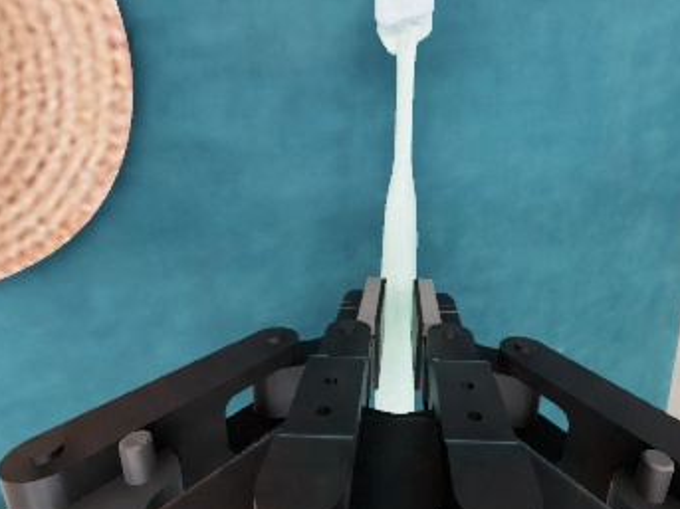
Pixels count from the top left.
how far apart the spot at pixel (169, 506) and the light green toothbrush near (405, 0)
0.127 m

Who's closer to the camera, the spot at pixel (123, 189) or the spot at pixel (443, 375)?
the spot at pixel (443, 375)

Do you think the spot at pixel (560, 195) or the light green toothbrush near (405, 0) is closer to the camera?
the light green toothbrush near (405, 0)

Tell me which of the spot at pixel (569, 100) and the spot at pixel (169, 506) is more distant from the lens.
the spot at pixel (569, 100)

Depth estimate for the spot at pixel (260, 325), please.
0.209 m

